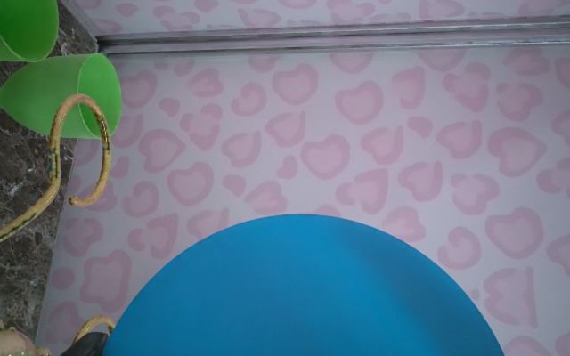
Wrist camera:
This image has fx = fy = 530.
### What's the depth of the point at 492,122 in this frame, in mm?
761 mm

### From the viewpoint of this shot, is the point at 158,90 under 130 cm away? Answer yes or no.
yes

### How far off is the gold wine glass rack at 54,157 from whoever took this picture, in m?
0.216 m

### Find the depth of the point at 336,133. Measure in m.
0.796 m

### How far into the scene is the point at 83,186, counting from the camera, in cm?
83.3 cm

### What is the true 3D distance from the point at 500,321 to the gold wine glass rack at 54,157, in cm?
62.6 cm

